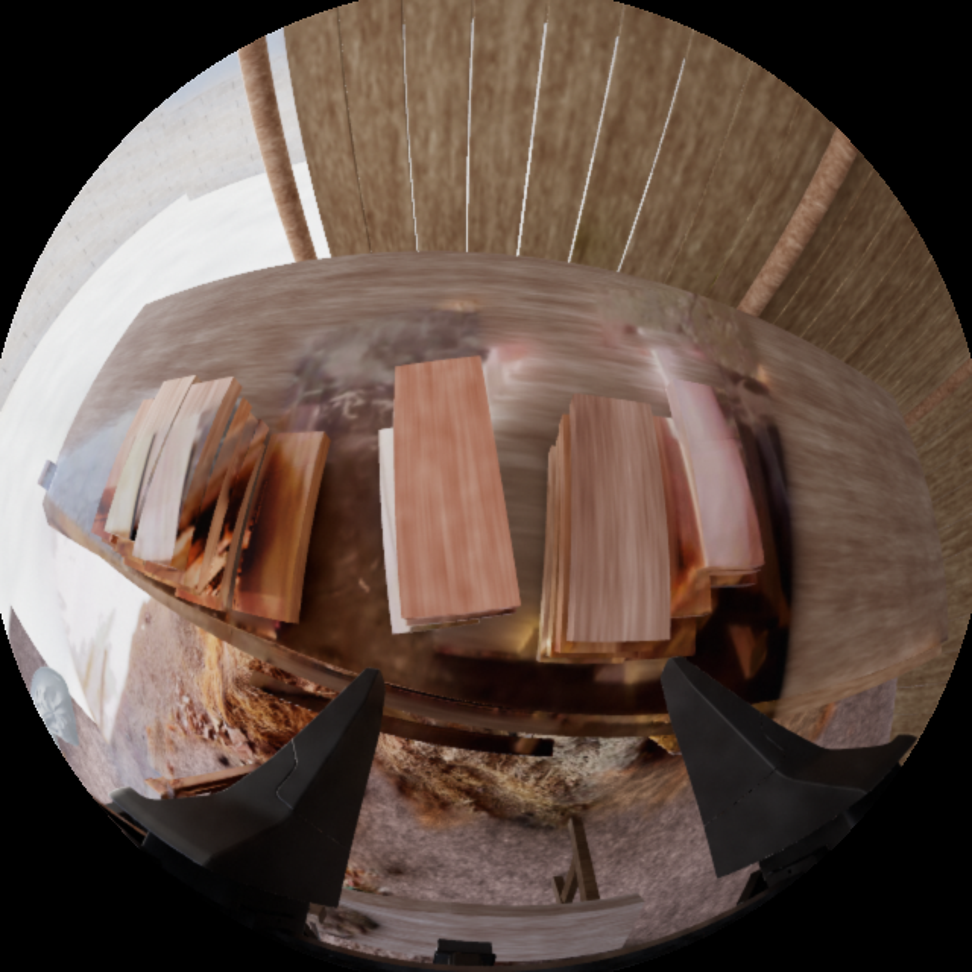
Planning a pinch grasp: is the reddish plank seen at column 433, row 415 narrower than the 0.04 m finger gap?
no
Is it the reddish plank seen at column 433, row 415 or the orange-brown plank seen at column 271, row 517 that's closer to the camera? Tell me briefly.
The reddish plank, by the look of it.
